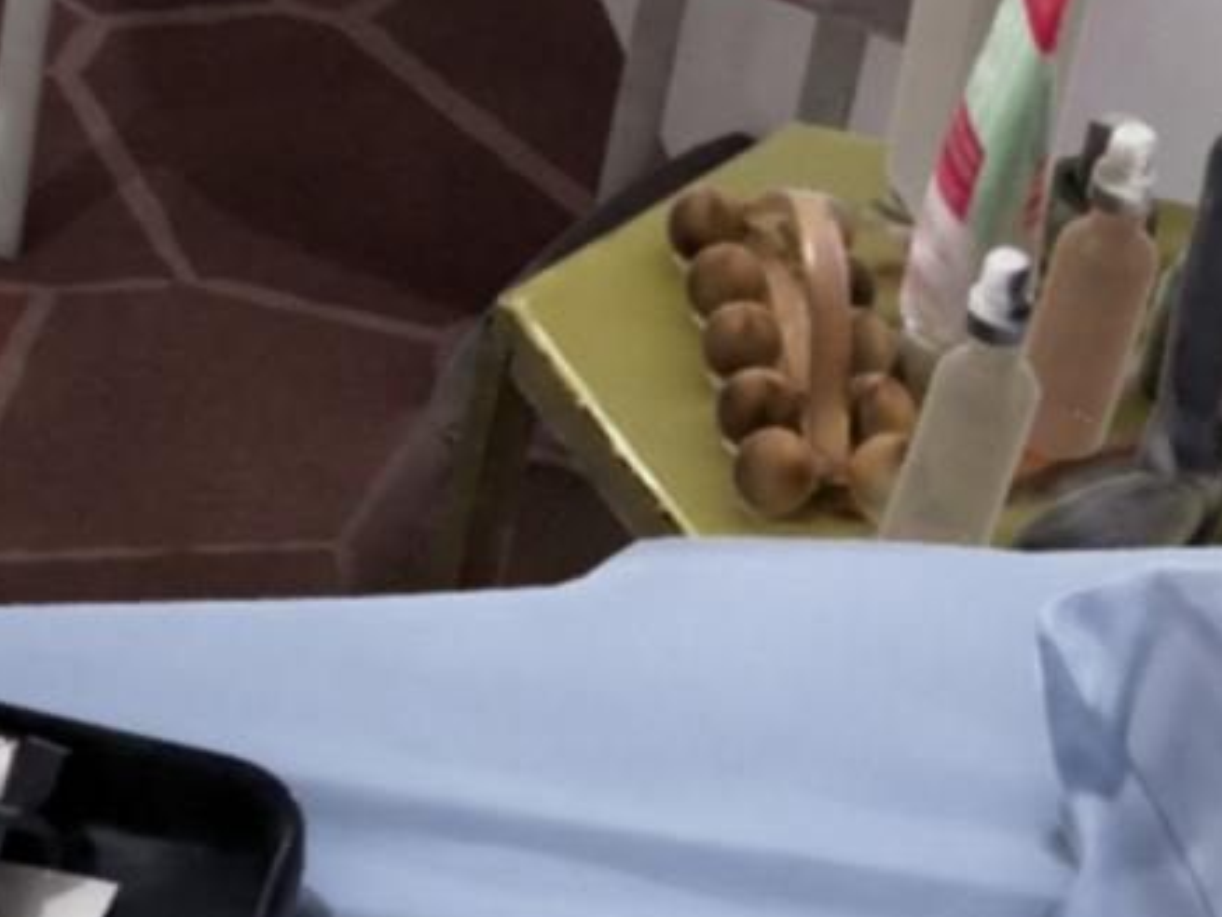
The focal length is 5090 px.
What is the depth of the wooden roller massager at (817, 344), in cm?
184.6
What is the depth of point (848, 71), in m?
2.552
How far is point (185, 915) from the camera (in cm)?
126.3
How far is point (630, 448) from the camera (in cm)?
179.4
